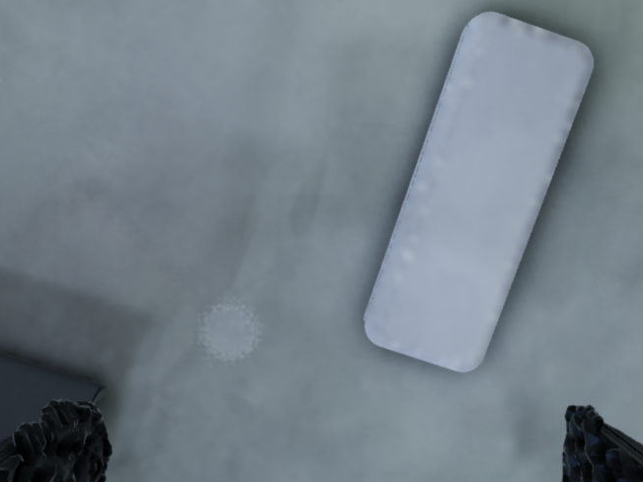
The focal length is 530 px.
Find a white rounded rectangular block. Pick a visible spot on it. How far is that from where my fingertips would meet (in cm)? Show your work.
Where the fingertips would meet: at (333, 434), depth ~ 9.4 cm
White rounded rectangular block: at (480, 144), depth ~ 19.5 cm
Forward = object depth - fingertip depth = 19.5 - 9.4 = 10.1 cm
Right of the fingertips ~ 4.9 cm
Down from the fingertips ~ -6.5 cm
Total distance = sqrt(forward**2 + right**2 + down**2) = sqrt(10.1**2 + 4.9**2 + (-6.5)**2) = 13.0 cm
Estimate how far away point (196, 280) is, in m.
0.220
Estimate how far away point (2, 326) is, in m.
0.222
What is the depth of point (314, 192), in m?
0.215
